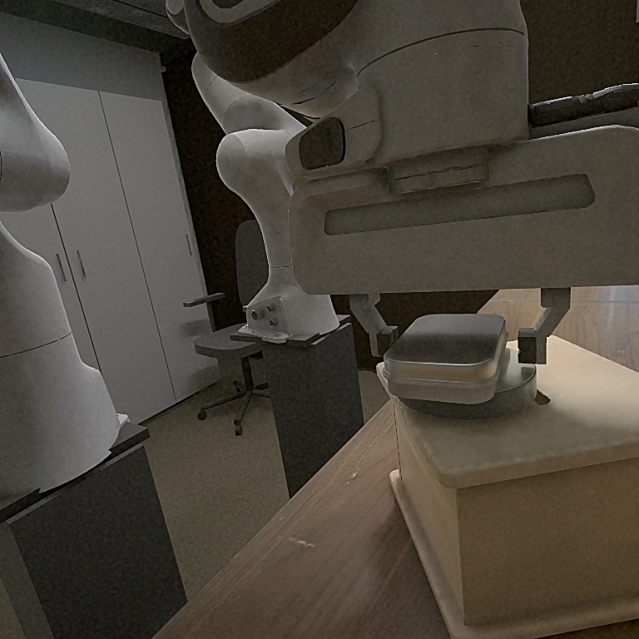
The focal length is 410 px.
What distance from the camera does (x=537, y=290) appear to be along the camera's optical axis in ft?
2.985

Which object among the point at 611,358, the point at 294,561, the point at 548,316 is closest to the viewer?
the point at 548,316

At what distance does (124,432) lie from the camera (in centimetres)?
50.0

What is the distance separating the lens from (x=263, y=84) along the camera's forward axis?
231 millimetres

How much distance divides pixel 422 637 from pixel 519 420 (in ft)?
0.436

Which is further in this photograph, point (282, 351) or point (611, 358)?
point (282, 351)

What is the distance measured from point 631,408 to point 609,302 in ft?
2.168

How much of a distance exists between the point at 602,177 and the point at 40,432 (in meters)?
0.500

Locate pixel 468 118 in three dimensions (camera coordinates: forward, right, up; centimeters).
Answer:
(18.7, 6.8, 9.2)

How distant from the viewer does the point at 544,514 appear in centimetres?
20.6

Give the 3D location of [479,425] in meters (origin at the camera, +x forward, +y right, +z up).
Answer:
(0.222, 0.087, -0.058)

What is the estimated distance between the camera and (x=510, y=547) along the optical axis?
0.209 meters

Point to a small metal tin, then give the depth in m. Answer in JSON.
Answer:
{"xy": [421, 391], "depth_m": 0.223}

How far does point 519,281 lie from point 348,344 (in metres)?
0.659

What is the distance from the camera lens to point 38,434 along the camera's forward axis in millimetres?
409

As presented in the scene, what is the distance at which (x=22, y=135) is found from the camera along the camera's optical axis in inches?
16.16

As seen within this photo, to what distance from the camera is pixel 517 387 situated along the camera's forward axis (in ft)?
0.742

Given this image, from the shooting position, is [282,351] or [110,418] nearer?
[110,418]
